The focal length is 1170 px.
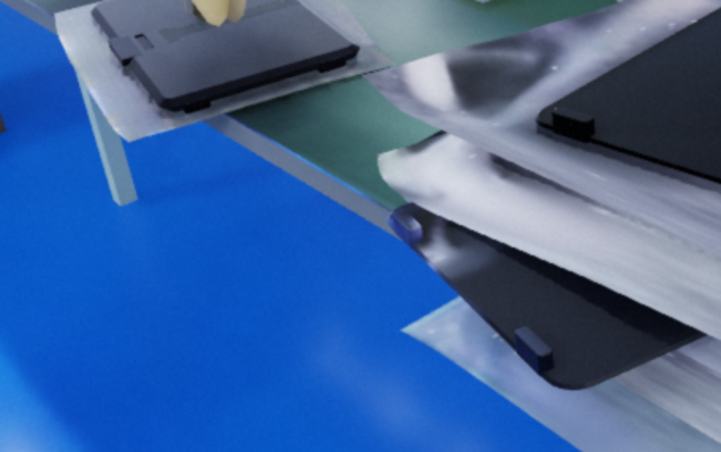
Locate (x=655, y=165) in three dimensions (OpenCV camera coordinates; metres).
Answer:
(0.150, -0.031, 0.585)

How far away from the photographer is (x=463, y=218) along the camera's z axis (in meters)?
0.60

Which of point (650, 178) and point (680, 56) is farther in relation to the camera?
point (680, 56)

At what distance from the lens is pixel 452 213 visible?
2.005 feet

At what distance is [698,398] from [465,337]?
0.18 metres

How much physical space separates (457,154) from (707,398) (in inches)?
7.91

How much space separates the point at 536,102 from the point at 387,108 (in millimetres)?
363

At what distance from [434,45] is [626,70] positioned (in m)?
0.48

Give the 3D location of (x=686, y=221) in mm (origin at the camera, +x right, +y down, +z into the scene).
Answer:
(149, -2, 524)

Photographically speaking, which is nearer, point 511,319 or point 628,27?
point 511,319

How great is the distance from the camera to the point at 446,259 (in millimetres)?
636

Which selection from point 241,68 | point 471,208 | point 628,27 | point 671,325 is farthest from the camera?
point 241,68

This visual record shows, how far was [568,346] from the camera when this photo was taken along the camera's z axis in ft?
1.81

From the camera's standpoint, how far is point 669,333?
549 millimetres

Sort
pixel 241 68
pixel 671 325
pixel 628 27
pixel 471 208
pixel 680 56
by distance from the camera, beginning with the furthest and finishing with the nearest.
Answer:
pixel 241 68, pixel 628 27, pixel 680 56, pixel 471 208, pixel 671 325

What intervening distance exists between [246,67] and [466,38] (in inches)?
8.50

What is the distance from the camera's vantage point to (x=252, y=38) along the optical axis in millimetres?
1164

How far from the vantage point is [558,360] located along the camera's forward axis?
545 millimetres

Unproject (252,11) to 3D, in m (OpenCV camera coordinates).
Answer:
(-0.113, -0.225, 1.232)

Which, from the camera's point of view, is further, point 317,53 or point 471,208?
point 317,53

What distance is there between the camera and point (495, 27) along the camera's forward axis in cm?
114.9

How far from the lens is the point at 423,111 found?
65.2 cm

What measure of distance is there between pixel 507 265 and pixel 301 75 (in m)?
0.53
